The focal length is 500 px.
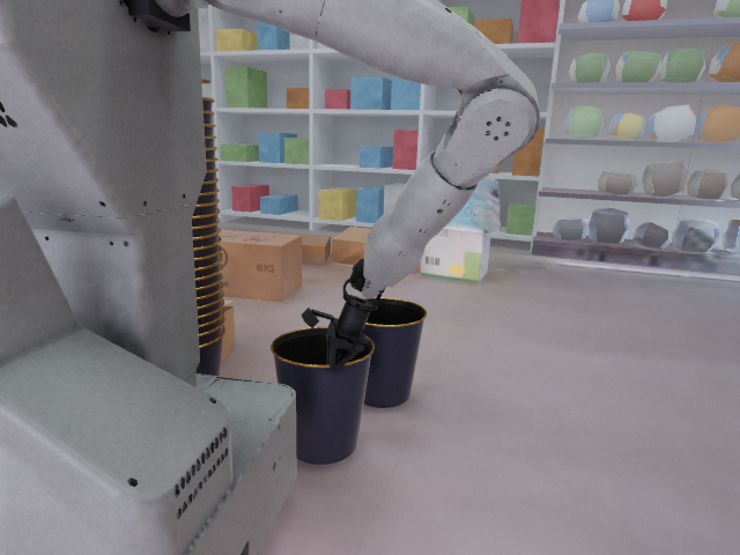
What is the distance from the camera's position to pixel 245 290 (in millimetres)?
2349

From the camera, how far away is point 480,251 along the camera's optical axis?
2710mm

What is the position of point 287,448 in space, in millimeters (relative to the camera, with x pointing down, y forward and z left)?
(325, 945, 158)

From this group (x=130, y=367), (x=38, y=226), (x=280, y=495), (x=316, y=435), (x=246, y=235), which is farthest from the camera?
(x=246, y=235)

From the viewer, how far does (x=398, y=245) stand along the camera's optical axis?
0.907 metres

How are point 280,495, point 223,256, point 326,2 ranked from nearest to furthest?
point 326,2
point 280,495
point 223,256

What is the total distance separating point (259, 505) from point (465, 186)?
2.049ft

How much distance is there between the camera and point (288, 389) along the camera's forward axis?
1000 millimetres

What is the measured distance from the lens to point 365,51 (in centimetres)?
66.2

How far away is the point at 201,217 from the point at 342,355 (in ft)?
1.421

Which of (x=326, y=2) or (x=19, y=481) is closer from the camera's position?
(x=19, y=481)

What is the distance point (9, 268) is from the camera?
1.824 ft

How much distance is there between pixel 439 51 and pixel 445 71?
2.7cm

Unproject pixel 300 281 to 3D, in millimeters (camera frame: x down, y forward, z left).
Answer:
(21, 2551, 360)

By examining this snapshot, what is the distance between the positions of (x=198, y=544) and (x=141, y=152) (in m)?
0.523

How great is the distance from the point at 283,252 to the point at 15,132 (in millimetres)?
1721

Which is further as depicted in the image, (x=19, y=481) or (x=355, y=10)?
(x=355, y=10)

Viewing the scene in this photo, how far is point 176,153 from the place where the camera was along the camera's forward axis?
2.550 feet

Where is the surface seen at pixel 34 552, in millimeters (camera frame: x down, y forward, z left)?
(313, 565, 383)

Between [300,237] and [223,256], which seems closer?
[223,256]

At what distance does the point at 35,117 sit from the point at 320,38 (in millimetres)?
358

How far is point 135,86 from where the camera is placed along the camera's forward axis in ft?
2.198

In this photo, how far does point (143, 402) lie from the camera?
632 mm
